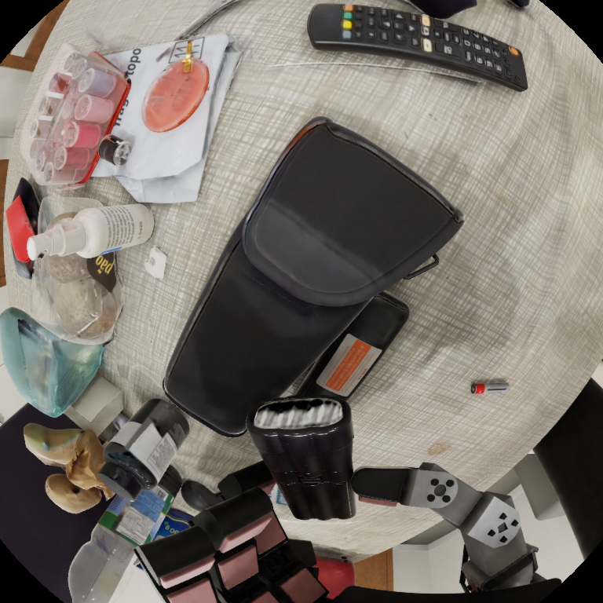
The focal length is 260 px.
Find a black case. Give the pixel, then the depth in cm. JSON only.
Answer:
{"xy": [265, 314], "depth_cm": 13.4}

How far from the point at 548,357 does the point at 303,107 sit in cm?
32.7

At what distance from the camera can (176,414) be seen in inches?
10.32

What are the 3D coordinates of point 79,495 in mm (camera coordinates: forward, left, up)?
(169, 258, -225)

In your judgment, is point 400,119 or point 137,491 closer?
point 400,119

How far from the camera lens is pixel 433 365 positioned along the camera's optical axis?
0.683 feet

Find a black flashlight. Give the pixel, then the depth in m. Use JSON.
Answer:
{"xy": [284, 426], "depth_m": 0.104}

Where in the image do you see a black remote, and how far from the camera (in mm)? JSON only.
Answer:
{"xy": [382, 38], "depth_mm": 109}

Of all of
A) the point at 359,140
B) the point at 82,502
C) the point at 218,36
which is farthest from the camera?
the point at 82,502

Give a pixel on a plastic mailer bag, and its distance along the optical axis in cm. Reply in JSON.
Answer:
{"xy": [170, 174], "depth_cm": 16.8}

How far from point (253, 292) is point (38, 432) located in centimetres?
29.4

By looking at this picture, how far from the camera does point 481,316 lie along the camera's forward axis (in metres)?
0.19

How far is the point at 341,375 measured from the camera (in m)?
0.20

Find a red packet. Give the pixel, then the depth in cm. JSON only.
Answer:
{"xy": [19, 243], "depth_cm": 17.1}

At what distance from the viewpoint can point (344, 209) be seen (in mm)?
105

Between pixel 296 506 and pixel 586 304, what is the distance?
329 millimetres

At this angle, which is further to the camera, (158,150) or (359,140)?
(158,150)

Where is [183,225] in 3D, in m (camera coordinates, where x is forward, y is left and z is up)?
(0.196, 0.097, 0.062)

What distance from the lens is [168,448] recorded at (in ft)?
0.75

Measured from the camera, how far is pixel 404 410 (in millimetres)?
228

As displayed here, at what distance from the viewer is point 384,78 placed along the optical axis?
0.14 metres

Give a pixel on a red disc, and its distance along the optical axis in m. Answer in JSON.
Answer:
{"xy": [185, 95], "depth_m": 0.142}

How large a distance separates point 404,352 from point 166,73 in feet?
1.01
